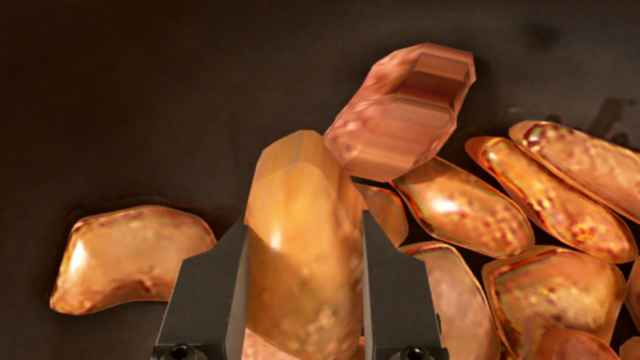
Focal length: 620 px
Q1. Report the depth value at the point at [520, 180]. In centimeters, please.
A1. 18.3

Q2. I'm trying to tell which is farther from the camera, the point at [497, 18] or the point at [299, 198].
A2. point at [497, 18]

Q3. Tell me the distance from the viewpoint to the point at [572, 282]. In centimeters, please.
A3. 17.8

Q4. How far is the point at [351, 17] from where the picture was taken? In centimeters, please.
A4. 19.0

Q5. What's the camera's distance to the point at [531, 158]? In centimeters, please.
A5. 18.4

